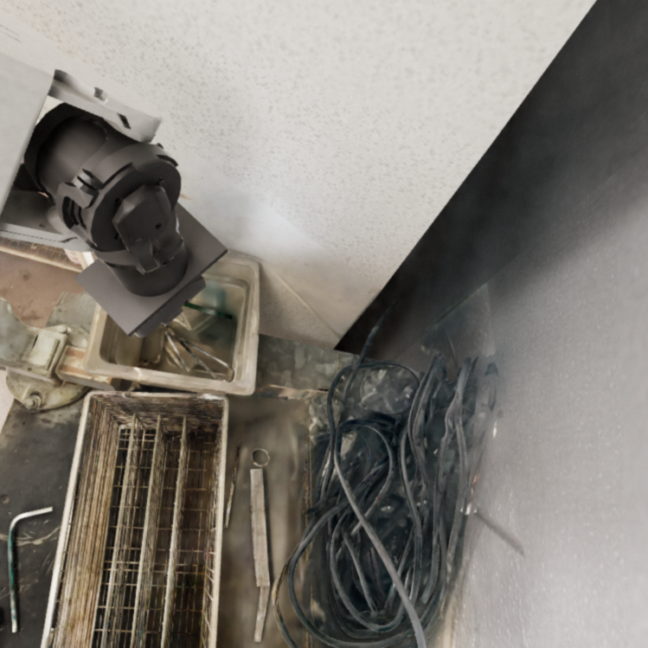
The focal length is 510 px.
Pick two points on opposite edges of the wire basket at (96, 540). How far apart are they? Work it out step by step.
Real size ≈ 15.6 cm
Edge pixels: (62, 517), (222, 525)
Apparent size = √((222 − 62)² + (525 − 517)²) = 160 px
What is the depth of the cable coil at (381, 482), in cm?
65.6
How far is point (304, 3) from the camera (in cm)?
31.9
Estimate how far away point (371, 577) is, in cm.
65.6
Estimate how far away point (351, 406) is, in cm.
73.8
